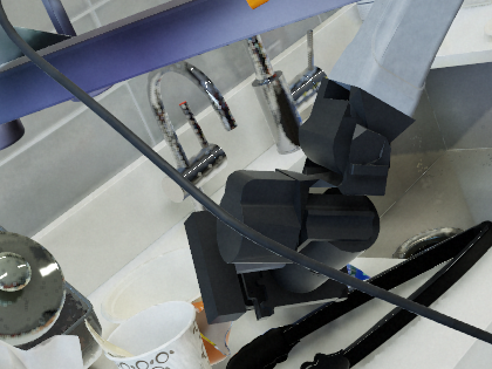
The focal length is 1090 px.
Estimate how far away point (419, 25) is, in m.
0.837
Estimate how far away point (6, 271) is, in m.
1.066
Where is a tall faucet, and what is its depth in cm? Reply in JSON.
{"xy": [289, 96], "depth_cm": 154.3}
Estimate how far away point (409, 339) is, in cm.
100.8
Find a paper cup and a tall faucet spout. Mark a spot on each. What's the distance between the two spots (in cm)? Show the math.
Paper cup: pixel (169, 357), depth ≈ 93.8 cm
Tall faucet spout: pixel (259, 60), depth ≈ 152.2 cm
Difference in the image plane ≈ 35.7 cm
Depth difference = 152.2 - 93.8 = 58.4 cm
Distance = √(difference in the image plane² + depth difference²) = √(35.7² + 58.4²) = 68.4 cm
